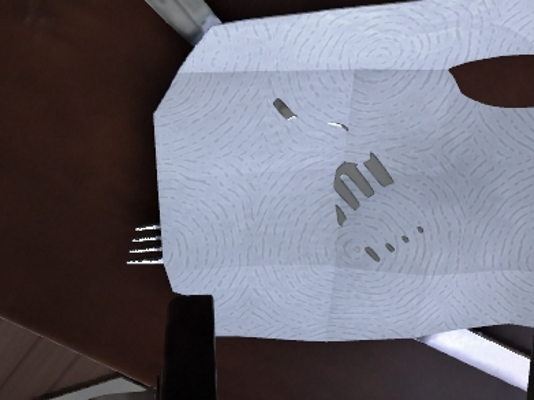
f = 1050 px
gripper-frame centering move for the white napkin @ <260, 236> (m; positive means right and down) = [-0.002, 0.058]
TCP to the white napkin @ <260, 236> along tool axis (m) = 0.201
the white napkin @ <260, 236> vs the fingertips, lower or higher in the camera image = higher
